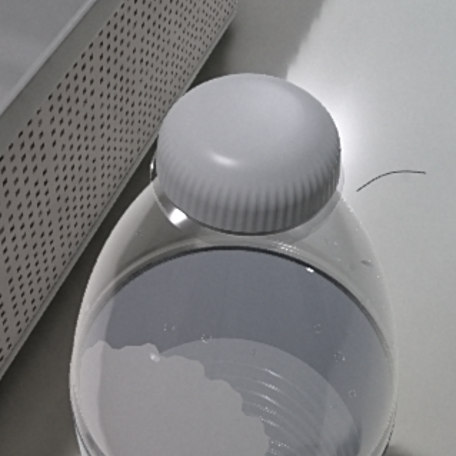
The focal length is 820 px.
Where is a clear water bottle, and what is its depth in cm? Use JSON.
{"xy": [183, 380], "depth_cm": 12.5}
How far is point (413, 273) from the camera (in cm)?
35.1
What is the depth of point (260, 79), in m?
0.116
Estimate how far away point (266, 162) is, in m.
0.106
